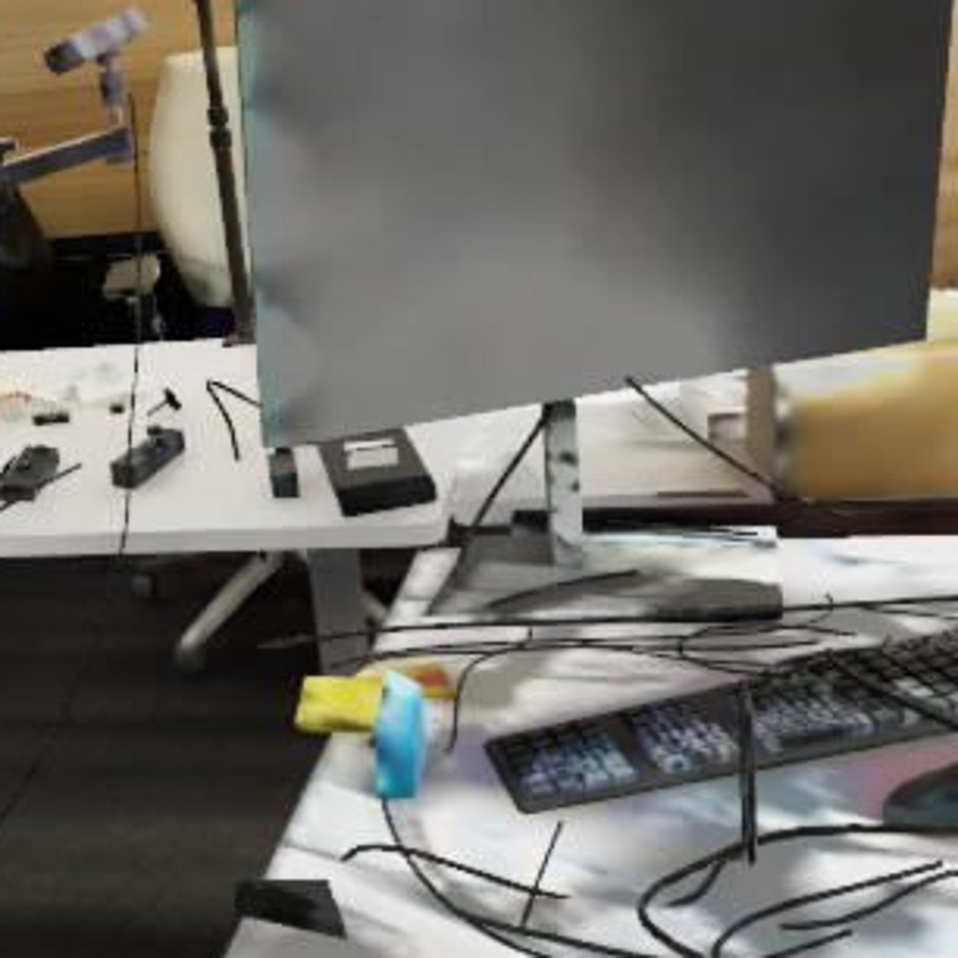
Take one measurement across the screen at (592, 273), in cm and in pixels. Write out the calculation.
Real size ≈ 55.6 cm
Opposite edges: (253, 295), (932, 252)
Size in pixels = √((932 - 253)² + (295 - 252)²) = 680 px
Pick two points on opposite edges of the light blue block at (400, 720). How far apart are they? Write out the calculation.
Real size ≈ 8.4 cm
Opposite edges: (400, 677), (400, 797)
Size in pixels = 797 - 677 = 120 px
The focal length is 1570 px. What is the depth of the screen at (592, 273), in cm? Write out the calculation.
Distance = focal length · real size / size in pixels = 1570 · 55.6 / 680 = 128.4 cm
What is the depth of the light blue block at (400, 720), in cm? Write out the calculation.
Distance = focal length · real size / size in pixels = 1570 · 8.4 / 120 = 109.9 cm
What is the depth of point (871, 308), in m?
1.27
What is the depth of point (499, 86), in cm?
115.9
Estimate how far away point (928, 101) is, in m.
1.23
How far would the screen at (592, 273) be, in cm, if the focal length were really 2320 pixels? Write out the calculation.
Distance = focal length · real size / size in pixels = 2320 · 55.6 / 680 = 189.7 cm
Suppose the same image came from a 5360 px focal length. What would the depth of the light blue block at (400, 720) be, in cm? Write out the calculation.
Distance = focal length · real size / size in pixels = 5360 · 8.4 / 120 = 375.2 cm
